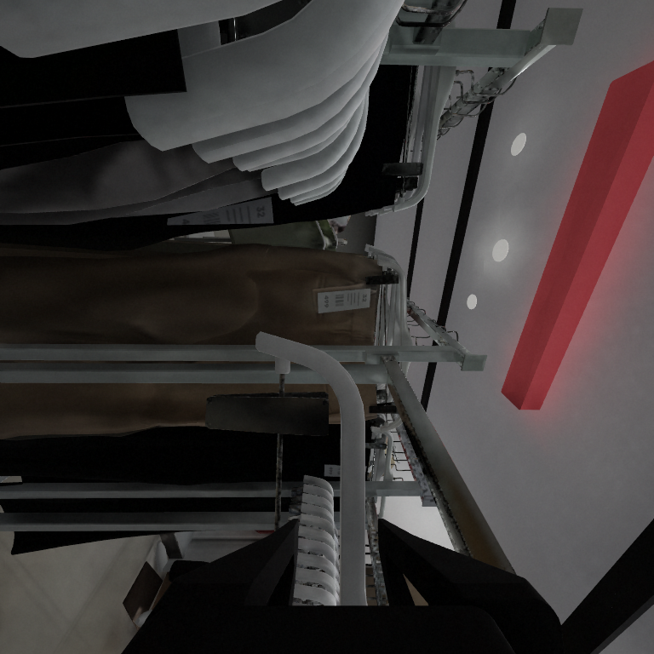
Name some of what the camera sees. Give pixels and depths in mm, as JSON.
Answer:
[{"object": "hanging garment", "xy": [250, 211], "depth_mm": 242}, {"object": "white clip hanger", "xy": [220, 415], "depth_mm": 125}, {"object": "hanging clothes", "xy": [290, 299], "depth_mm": 480}]

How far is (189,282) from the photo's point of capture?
46.8 cm

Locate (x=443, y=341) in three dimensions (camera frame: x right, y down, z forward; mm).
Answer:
(243, 29, 513)

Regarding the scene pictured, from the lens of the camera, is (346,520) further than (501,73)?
No

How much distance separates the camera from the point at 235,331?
492 millimetres

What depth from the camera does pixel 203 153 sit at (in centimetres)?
7.3

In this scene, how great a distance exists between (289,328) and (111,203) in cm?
35.3

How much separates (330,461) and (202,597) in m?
0.63

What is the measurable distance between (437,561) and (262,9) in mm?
161

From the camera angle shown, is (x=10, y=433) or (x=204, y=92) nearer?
(x=204, y=92)

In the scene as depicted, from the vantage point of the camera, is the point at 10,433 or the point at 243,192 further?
the point at 10,433

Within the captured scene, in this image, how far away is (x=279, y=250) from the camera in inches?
18.93

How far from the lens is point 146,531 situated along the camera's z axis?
0.67 m

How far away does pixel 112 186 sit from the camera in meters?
0.14

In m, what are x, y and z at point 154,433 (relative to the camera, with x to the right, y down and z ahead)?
(-0.389, 0.239, 0.553)

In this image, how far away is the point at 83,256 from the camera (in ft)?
1.62

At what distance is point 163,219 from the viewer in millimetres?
409

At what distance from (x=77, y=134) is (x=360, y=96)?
88mm
